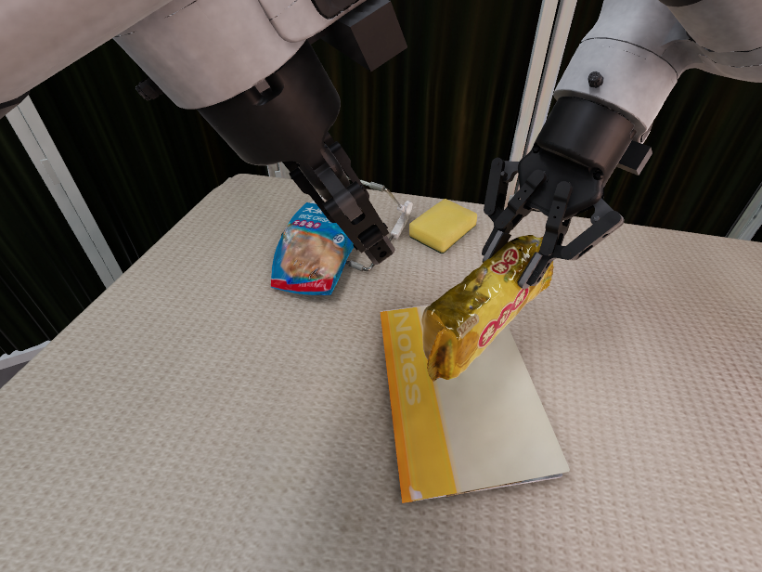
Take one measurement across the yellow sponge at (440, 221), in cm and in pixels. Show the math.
Real size ≈ 7.5 cm
Endpoints: (429, 208), (457, 241)
Size in the image = √((457 − 429)² + (241 − 208)²) = 43 px
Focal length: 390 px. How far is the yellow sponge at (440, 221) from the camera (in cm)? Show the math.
Distance = focal length × real size ÷ size in the image = 390 × 7.5 ÷ 43 = 68.0 cm
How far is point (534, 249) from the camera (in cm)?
39.5
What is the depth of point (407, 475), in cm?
33.9
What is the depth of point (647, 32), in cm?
30.1
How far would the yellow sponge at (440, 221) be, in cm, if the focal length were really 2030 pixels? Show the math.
Distance = focal length × real size ÷ size in the image = 2030 × 7.5 ÷ 43 = 354.1 cm
